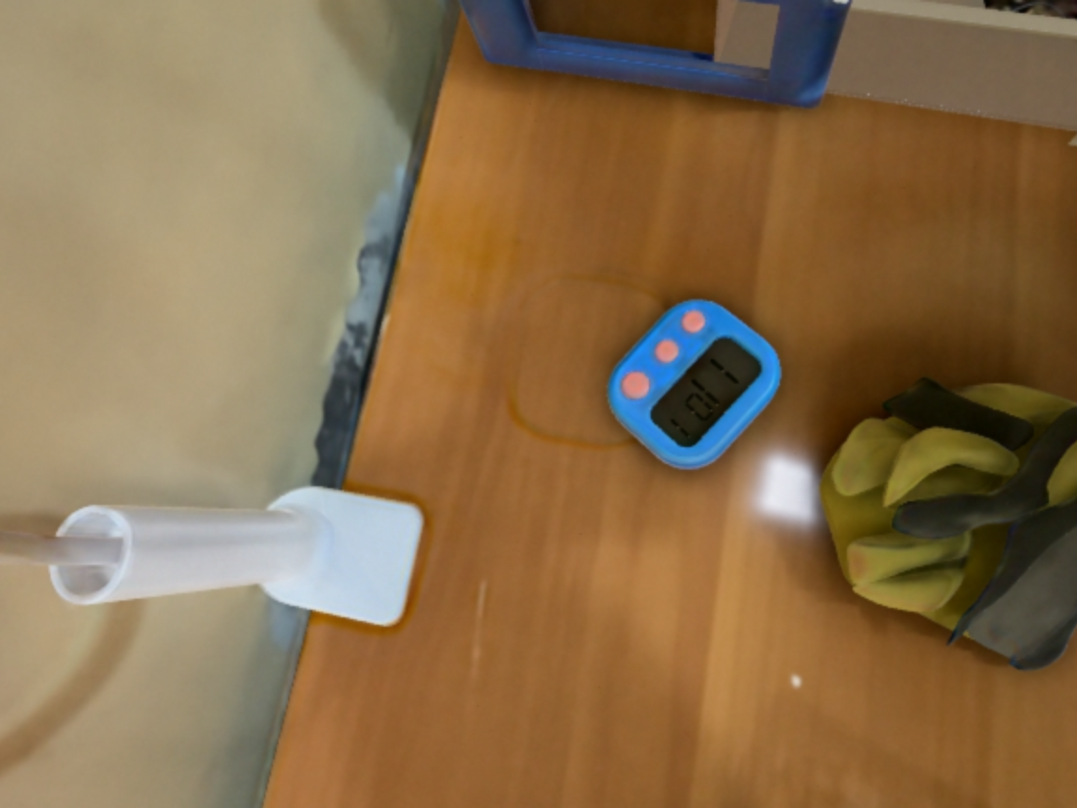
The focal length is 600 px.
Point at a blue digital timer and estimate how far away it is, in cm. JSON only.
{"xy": [689, 403], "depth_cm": 26.2}
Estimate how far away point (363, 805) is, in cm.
26.3
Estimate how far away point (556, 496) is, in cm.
27.8
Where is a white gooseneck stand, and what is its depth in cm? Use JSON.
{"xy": [369, 584], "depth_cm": 27.8}
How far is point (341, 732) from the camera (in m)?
0.27
